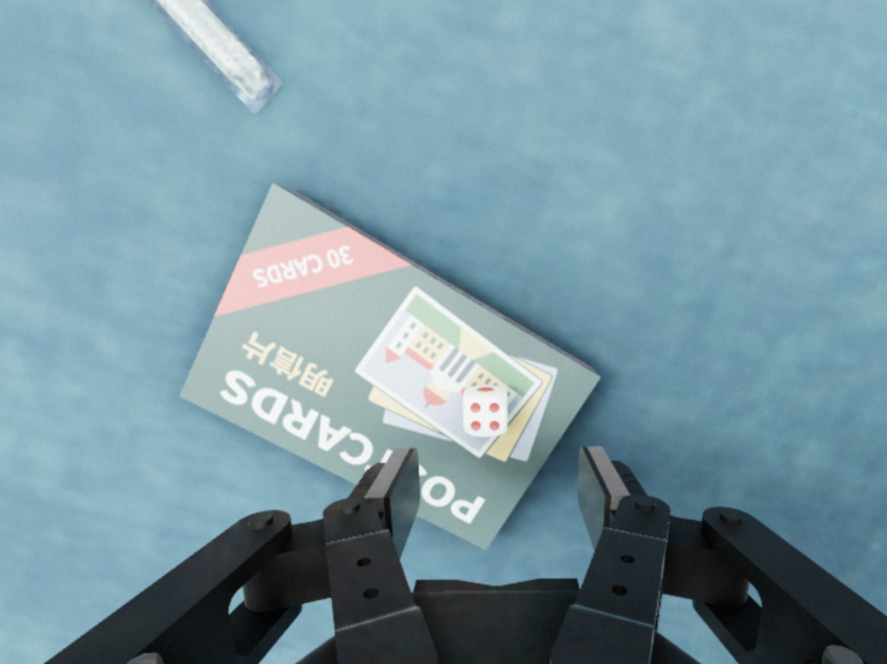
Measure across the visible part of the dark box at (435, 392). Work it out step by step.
Real span ≈ 14.4 cm
Edge pixels: (226, 288), (551, 451)
Apparent span = √((551 − 226)² + (451 − 288)²) = 364 px
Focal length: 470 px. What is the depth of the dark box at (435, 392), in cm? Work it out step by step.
Distance from the camera = focal length × real span / apparent span = 470 × 14.4 / 364 = 18.6 cm
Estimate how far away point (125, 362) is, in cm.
20.4
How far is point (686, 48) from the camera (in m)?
0.177
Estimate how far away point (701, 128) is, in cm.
18.4
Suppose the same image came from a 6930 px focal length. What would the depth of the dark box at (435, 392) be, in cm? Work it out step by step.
Distance from the camera = focal length × real span / apparent span = 6930 × 14.4 / 364 = 274.2 cm
